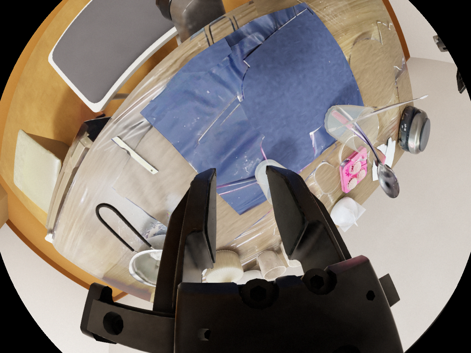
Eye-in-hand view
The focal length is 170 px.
How far apart are the jaw tips and the metal pot seen at (143, 265) (mm)?
=> 306 mm
How distant is the beige cup seen at (268, 259) from the gripper fingertips (mm)?
=> 321 mm
Determine whether the gripper is lined up with the blue mat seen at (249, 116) to a tolerance of 50 mm. (yes/no)
=> yes
Tell me the along-axis distance from the gripper's tips to the point at (228, 96). Answer in mm.
=> 146 mm
Looking at the image, is the silver spoon situated on the gripper's left or right?
=> right
Looking down from my wrist, is the point at (301, 46) off to my left? (yes/no)
=> no
